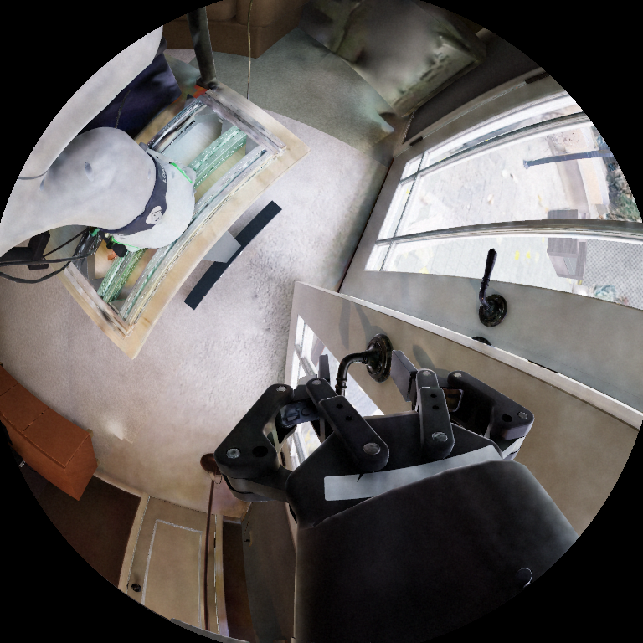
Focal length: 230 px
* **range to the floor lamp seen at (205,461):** 120.6 cm
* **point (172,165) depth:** 23.5 cm
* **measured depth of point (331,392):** 11.0 cm
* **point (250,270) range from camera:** 107.9 cm
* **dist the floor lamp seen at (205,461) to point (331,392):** 161.3 cm
